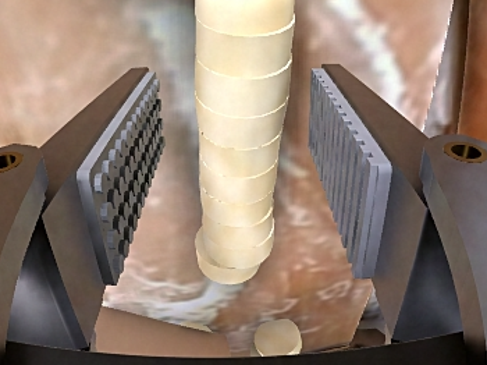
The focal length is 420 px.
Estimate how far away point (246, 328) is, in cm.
22.0
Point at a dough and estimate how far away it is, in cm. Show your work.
Location: (244, 98)
Opposite edges: (195, 87), (289, 86)
Span in the image = √((289 − 195)² + (87 − 86)²) = 94 px
Actual span ≈ 2.4 cm
Depth = focal length × actual span / span in the image = 420 × 2.4 / 94 = 10.7 cm
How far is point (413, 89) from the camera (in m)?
0.137
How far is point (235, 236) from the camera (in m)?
0.135
